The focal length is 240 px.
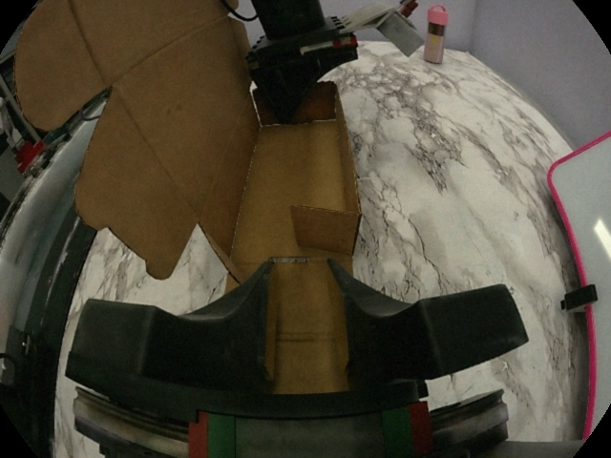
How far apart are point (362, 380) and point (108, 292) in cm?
23.3

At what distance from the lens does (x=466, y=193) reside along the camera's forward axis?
0.617ft

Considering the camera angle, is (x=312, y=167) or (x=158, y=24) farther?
(x=312, y=167)

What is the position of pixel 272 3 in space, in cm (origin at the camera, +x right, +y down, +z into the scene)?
(-2.6, -17.9, 13.2)

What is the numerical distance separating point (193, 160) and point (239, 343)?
0.105 metres

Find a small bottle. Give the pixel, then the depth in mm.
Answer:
[437,31], 309 mm

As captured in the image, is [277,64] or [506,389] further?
[277,64]

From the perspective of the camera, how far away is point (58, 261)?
20.2 centimetres

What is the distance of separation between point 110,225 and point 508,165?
33.7 centimetres

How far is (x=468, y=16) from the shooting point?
395mm

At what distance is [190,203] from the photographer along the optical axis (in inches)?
4.94

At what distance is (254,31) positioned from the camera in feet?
1.719

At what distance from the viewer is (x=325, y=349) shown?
0.132 m

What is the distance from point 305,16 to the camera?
14.4cm

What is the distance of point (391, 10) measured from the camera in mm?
127

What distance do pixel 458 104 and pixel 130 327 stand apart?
1.343ft

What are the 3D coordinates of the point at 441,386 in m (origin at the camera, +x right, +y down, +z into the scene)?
(0.084, 0.098, 0.111)

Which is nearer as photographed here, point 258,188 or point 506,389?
point 506,389
